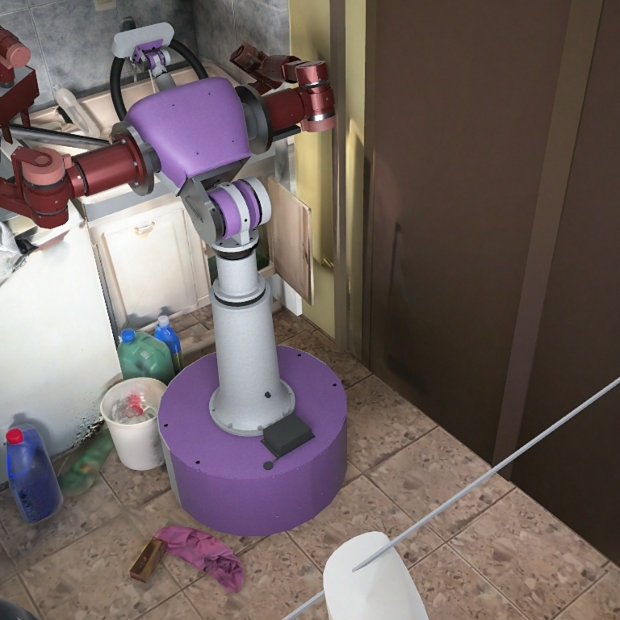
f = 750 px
> How far apart, point to point, are the blue jug @ <33, 477> and the black hose @ <115, 75>? A rough figure will do.
Straight line: 1.4 m.
> in the picture how much farther away the light-brown cabinet door @ <291, 255> is than the brown block @ <158, 550>
A rough figure will do.
Roughly 0.6 m farther from the camera.
> Roughly how far is the purple cloth @ <207, 550> from the light-brown cabinet door @ <291, 255> in the actual scene? A rough figure will do.
I get 1.1 m.
> Ranking the surface at <254, 241> and the purple cloth @ <207, 550> by distance from the camera, which comes out farther?
That's the purple cloth @ <207, 550>.
> depth from camera for the blue jug @ <33, 477>
A rough figure will do.
Approximately 2.2 m.
